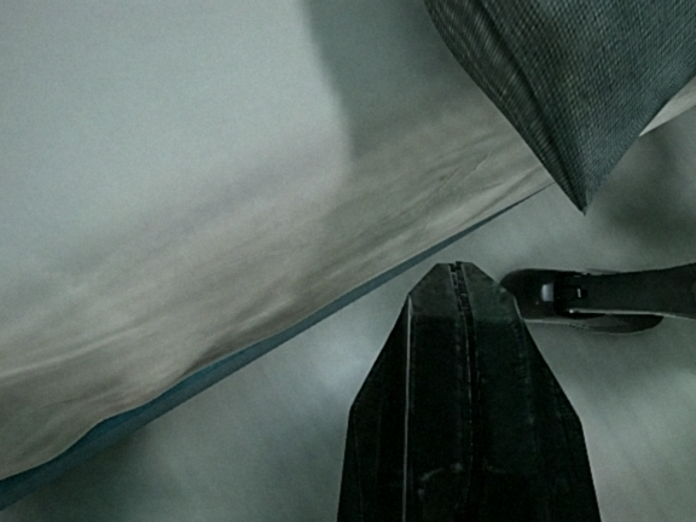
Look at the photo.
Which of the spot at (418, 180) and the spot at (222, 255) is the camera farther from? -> spot at (418, 180)
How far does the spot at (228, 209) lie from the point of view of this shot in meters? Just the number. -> 0.229
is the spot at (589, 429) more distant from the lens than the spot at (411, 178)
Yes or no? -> Yes.
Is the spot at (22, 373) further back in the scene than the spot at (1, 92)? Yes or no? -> Yes.
